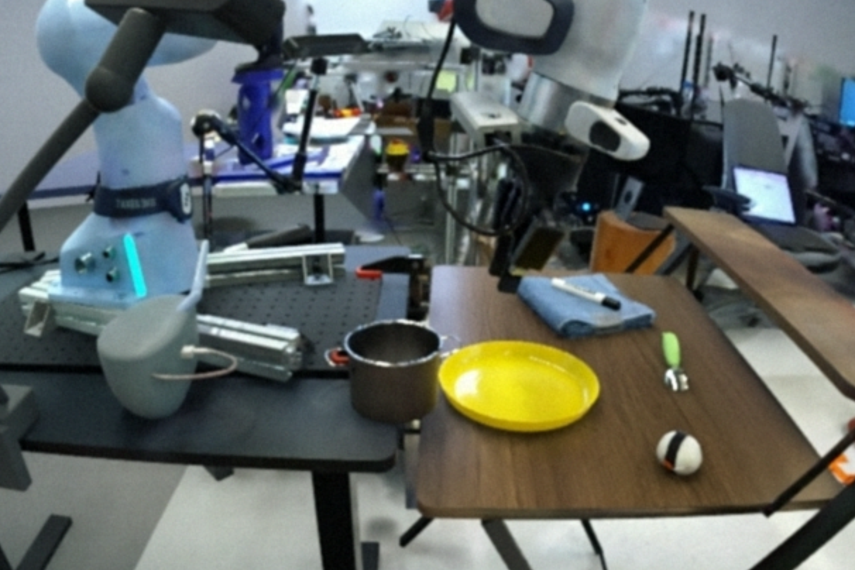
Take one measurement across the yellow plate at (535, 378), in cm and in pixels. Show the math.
True span ≈ 18.2 cm
Edge pixels: (441, 386), (598, 386)
Span in the image = 598 - 441 = 157 px
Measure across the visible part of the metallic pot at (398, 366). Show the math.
True span ≈ 11.1 cm
Edge pixels: (334, 348), (438, 388)
Span in the image = √((438 - 334)² + (388 - 348)²) = 111 px
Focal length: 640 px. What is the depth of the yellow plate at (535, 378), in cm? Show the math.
Distance = focal length × true span / span in the image = 640 × 18.2 / 157 = 74.2 cm
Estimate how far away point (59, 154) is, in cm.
31.1
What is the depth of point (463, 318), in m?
0.915
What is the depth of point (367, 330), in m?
0.650
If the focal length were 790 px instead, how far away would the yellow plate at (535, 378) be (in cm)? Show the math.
Distance = focal length × true span / span in the image = 790 × 18.2 / 157 = 91.6 cm
